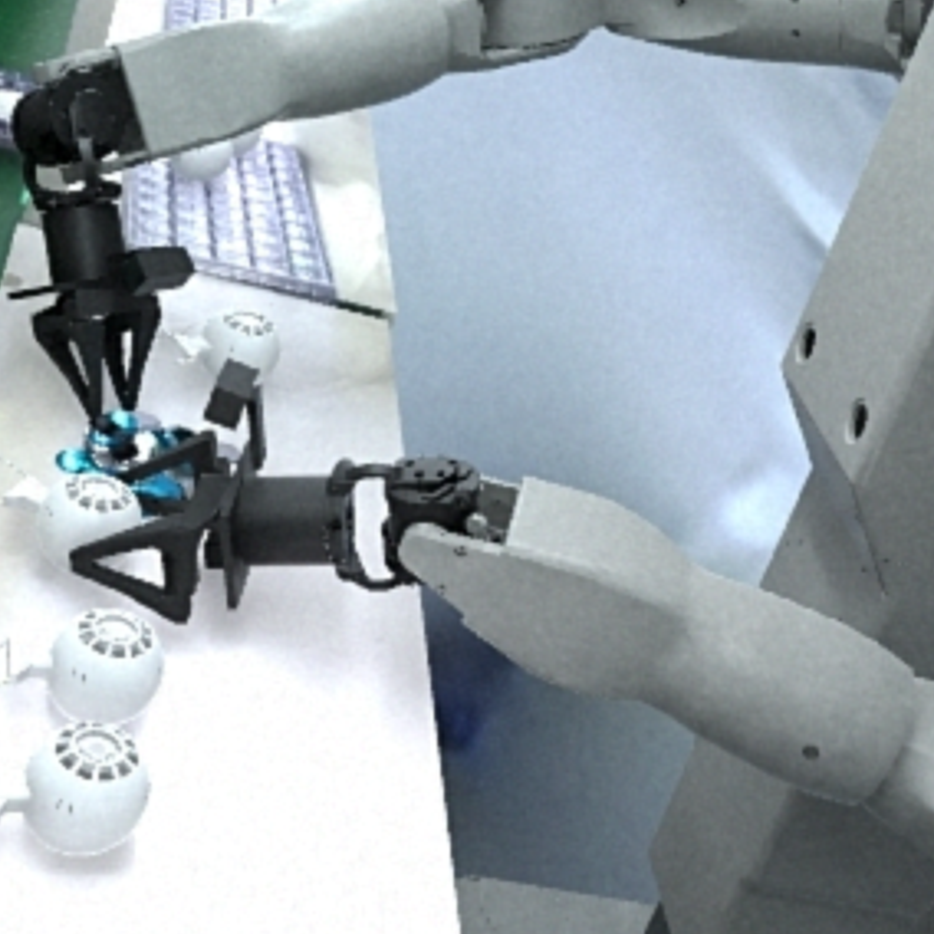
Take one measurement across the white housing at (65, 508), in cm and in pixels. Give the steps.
Real size: about 5.6 cm
Endpoints: (36, 536), (103, 473)
Size in the image = sqrt((103 - 36)^2 + (536 - 473)^2) = 92 px
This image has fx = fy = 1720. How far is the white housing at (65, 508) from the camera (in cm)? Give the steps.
Distance from the camera = focal length * real size / size in the image = 1720 * 5.6 / 92 = 104.7 cm
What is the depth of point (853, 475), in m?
1.165
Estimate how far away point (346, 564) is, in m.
1.077
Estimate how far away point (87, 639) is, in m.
0.973
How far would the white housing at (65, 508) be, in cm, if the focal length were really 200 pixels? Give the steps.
Distance from the camera = focal length * real size / size in the image = 200 * 5.6 / 92 = 12.2 cm
